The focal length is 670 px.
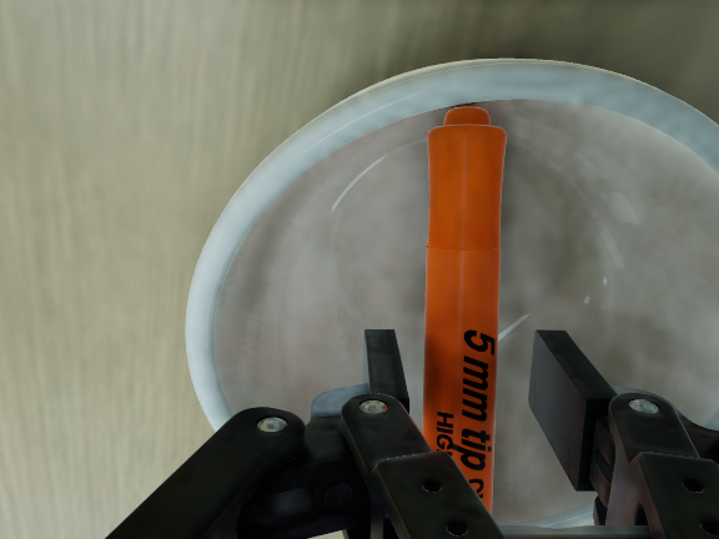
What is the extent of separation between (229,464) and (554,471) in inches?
4.56

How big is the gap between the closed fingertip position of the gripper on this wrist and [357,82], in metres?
0.078

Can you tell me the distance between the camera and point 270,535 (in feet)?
0.383

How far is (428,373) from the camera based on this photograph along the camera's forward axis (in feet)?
0.537

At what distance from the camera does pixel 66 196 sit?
19.4 cm

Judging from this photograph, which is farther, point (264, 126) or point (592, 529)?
point (264, 126)

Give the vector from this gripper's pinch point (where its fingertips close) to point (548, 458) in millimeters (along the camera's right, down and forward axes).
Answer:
(28, 30, 21)

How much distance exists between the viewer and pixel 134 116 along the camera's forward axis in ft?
0.595

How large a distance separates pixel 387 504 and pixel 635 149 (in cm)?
10.5

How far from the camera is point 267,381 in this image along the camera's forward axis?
17.9cm

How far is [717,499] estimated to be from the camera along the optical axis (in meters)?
0.093

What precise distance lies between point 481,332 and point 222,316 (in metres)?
0.060

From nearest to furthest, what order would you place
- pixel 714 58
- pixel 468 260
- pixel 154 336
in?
pixel 468 260
pixel 714 58
pixel 154 336

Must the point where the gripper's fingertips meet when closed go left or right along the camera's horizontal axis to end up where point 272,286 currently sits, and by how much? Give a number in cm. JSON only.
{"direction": "left", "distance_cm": 4.9}

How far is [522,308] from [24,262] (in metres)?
0.153

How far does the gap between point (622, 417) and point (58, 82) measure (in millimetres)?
157

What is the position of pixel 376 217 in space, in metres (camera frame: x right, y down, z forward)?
(0.005, -0.015, 0.189)

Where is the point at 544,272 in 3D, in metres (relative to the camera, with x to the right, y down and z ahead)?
(0.055, 0.001, 0.200)

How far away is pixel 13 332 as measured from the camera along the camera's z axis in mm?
221

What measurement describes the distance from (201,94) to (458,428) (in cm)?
10.8

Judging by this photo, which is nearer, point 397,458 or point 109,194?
point 397,458

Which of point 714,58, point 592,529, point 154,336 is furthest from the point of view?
point 154,336

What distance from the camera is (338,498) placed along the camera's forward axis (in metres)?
0.123

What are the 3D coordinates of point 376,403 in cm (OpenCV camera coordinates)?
(0.3, 2.4, 12.3)

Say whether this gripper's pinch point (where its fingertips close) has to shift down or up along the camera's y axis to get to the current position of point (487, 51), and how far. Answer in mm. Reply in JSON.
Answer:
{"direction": "up", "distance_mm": 80}

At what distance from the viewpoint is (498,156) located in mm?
155
